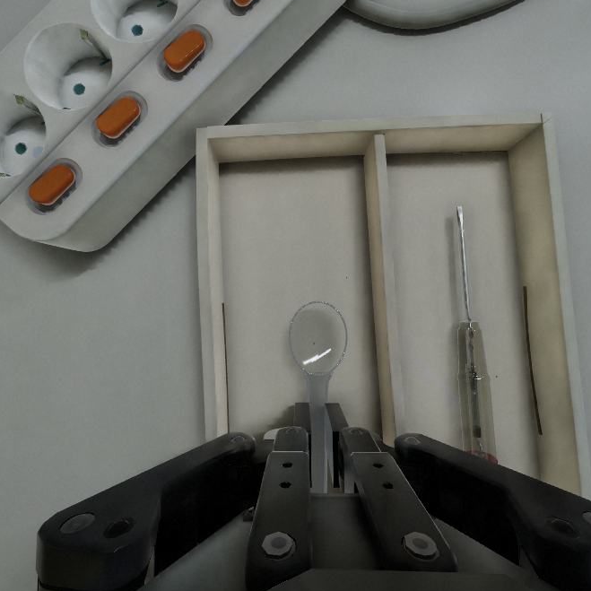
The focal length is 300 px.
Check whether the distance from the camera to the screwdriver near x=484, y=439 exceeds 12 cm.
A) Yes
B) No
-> A)
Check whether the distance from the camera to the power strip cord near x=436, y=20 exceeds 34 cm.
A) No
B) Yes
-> A)
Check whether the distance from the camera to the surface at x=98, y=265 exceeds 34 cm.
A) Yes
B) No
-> B)
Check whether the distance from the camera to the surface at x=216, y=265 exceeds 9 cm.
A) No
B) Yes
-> B)
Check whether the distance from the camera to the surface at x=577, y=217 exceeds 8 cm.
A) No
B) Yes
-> B)
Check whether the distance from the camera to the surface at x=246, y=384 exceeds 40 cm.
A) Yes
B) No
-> B)
